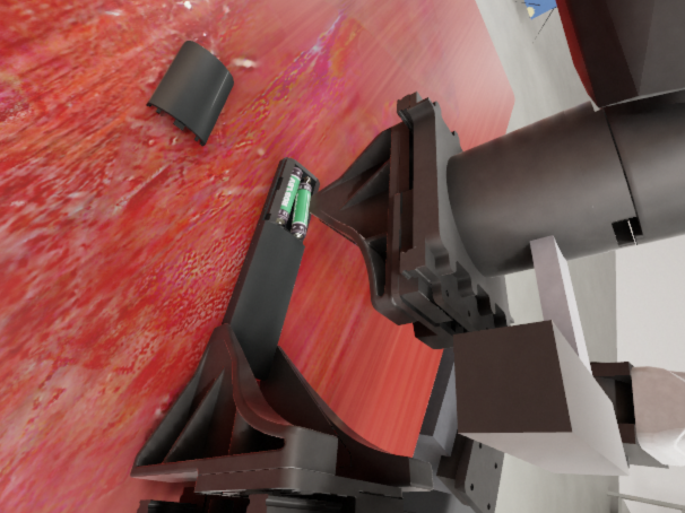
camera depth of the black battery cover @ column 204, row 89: 24 centimeters
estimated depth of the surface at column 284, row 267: 26 centimeters
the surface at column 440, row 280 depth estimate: 14 centimeters
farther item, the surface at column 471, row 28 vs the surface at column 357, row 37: the surface at column 471, row 28
